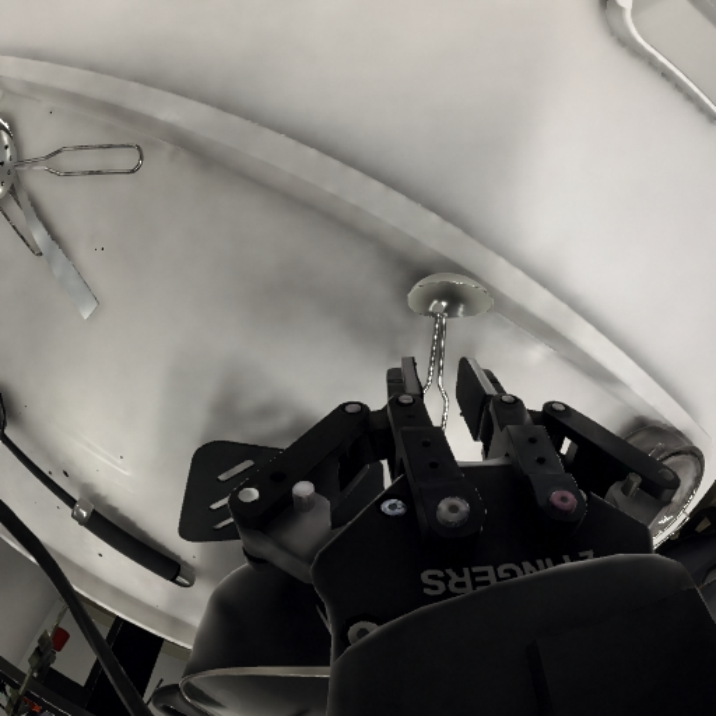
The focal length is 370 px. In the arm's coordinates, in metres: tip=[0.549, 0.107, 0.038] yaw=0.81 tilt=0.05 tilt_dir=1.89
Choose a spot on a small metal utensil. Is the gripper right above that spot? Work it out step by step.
Small metal utensil: pixel (455, 287)
Going straight down, the gripper lands at: (430, 366)
Offset right in the image ≈ 0.008 m
Offset up in the image ≈ 0.041 m
Image right, in the arm's axes = (cos(yaw), sin(yaw)) = (cos(0.81), sin(0.81)) = (0.689, 0.724)
Image up, in the arm's axes = (-sin(yaw), cos(yaw)) = (-0.724, 0.689)
Move = offset right × image right + offset up × image up = 0.008 × (0.689, 0.724) + 0.041 × (-0.724, 0.689) = (-0.024, 0.034) m
New position = tip + move = (0.549, 0.107) + (-0.024, 0.034) = (0.525, 0.141) m
Distance to move = √((-0.024)² + 0.034²) = 0.042 m
Lined up (within 0.02 m)? 0.042 ≥ 0.02, so no
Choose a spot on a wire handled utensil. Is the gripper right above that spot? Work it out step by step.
Wire handled utensil: pixel (4, 141)
Going straight down, the gripper lands at: (430, 366)
Offset right in the image ≈ -0.254 m
Offset up in the image ≈ 0.148 m
Image right, in the arm's axes = (cos(yaw), sin(yaw)) = (cos(0.81), sin(0.81)) = (0.689, 0.724)
Image up, in the arm's axes = (-sin(yaw), cos(yaw)) = (-0.724, 0.689)
Move = offset right × image right + offset up × image up = -0.254 × (0.689, 0.724) + 0.148 × (-0.724, 0.689) = (-0.282, -0.082) m
New position = tip + move = (0.549, 0.107) + (-0.282, -0.082) = (0.267, 0.025) m
Distance to move = √((-0.282)² + (-0.082)²) = 0.294 m
Lined up (within 0.02 m)? 0.294 ≥ 0.02, so no
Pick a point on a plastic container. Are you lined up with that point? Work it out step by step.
Plastic container: pixel (623, 32)
Going straight down, the gripper lands at: (430, 366)
Offset right in the image ≈ 0.107 m
Offset up in the image ≈ 0.197 m
Image right, in the arm's axes = (cos(yaw), sin(yaw)) = (cos(0.81), sin(0.81)) = (0.689, 0.724)
Image up, in the arm's axes = (-sin(yaw), cos(yaw)) = (-0.724, 0.689)
Move = offset right × image right + offset up × image up = 0.107 × (0.689, 0.724) + 0.197 × (-0.724, 0.689) = (-0.069, 0.213) m
New position = tip + move = (0.549, 0.107) + (-0.069, 0.213) = (0.480, 0.320) m
Distance to move = √((-0.069)² + 0.213²) = 0.224 m
Lined up (within 0.02 m)? 0.224 ≥ 0.02, so no
